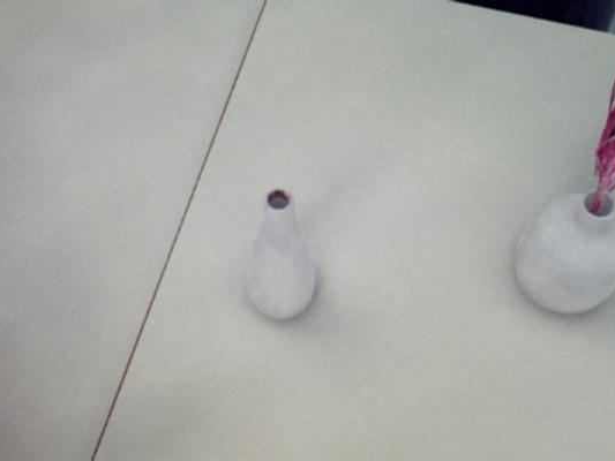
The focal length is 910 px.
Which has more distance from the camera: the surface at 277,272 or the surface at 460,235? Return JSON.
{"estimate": "surface at 460,235"}

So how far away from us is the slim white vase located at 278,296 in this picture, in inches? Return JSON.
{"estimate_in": 25.0}

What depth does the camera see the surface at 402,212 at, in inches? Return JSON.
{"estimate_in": 28.3}

